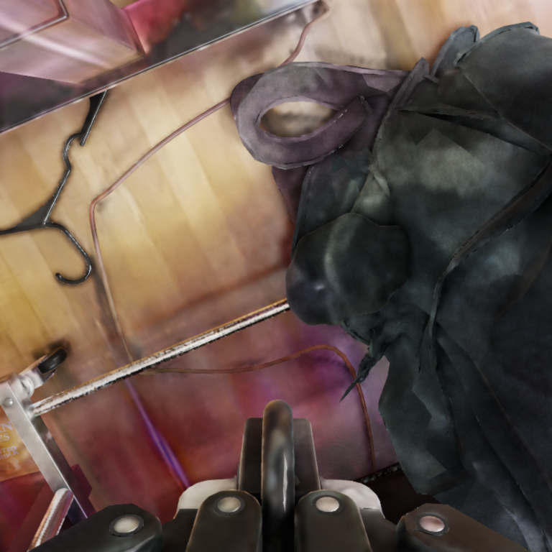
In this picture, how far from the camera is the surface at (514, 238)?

about 654 mm

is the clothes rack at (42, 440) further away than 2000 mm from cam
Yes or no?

no

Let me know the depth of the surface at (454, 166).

about 721 mm

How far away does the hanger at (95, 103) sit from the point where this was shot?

about 857 mm

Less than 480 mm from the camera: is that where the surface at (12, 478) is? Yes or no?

no

